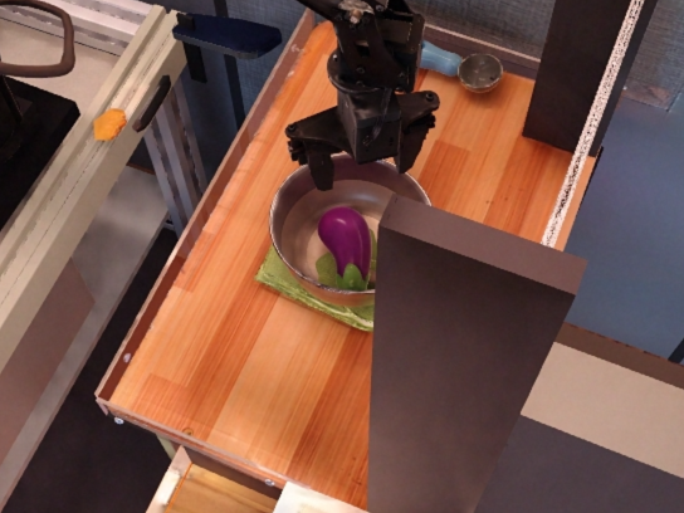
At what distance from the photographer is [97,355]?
125.4cm

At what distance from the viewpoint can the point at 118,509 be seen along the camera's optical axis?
1.16 m

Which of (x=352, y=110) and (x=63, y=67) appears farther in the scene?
(x=63, y=67)

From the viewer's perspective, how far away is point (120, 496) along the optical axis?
1166 millimetres

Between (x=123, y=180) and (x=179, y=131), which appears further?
(x=123, y=180)

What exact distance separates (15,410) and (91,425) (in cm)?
23.7

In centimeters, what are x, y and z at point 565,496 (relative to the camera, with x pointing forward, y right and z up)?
(116.2, 27.0, -29.0)

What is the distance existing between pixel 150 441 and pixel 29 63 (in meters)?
0.53

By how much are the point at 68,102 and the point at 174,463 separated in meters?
0.31

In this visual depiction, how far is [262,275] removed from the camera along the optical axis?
2.342ft

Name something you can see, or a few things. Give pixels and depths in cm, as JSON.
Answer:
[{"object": "purple brinjal", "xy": [342, 239], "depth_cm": 70.1}, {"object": "kitchen furniture", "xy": [180, 464], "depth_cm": 73.2}]

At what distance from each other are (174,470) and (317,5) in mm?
388

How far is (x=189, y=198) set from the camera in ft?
3.56

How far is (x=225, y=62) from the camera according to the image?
1.04 m

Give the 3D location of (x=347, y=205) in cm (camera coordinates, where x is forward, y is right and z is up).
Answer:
(73.7, 0.4, 3.9)

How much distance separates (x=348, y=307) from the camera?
27.32 inches

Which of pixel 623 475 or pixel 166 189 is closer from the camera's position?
pixel 166 189

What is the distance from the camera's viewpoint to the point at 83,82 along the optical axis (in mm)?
870
